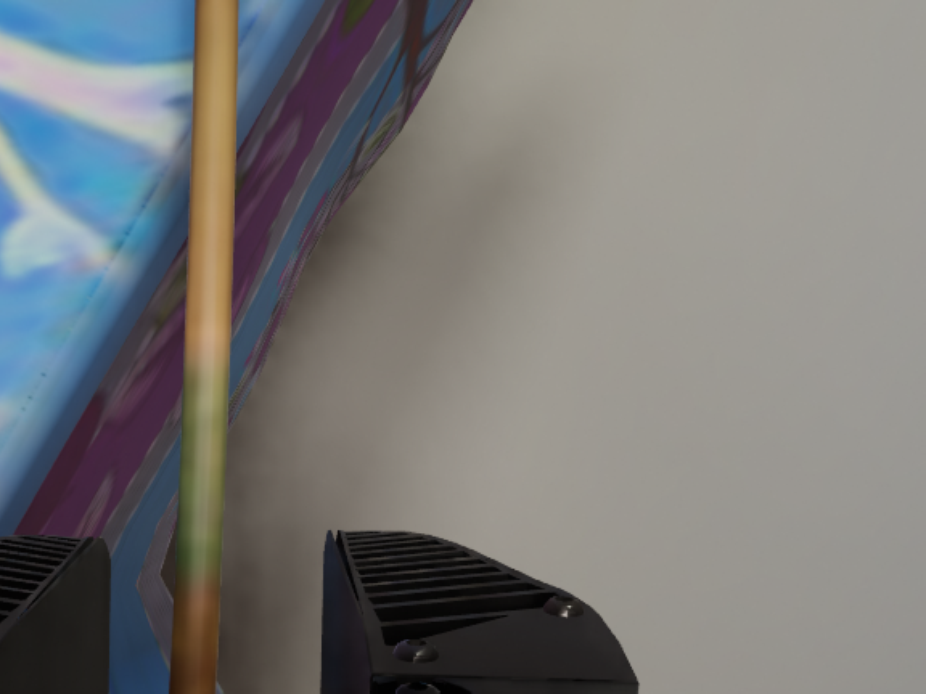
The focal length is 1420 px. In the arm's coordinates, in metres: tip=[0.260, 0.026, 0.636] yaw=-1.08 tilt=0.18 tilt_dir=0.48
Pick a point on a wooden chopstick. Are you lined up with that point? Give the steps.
Wooden chopstick: pixel (195, 651)
Going straight down, the gripper lands at: (287, 496)
Offset right in the picture ≈ -0.004 m
Offset up in the picture ≈ -0.005 m
Picture right, in the arm's axes = (cos(yaw), sin(yaw)) = (cos(-1.08), sin(-1.08)) = (0.471, -0.882)
Picture up, in the arm's axes = (-sin(yaw), cos(yaw)) = (0.882, 0.471)
Move = offset right × picture right + offset up × picture up = -0.004 × (0.471, -0.882) + (-0.005) × (0.882, 0.471) = (-0.006, 0.001) m
New position = tip + move = (0.260, 0.026) + (-0.006, 0.001) = (0.254, 0.027) m
Distance to move = √((-0.006)² + 0.001²) = 0.006 m
Lined up (within 0.02 m)? 0.006 < 0.02, so yes
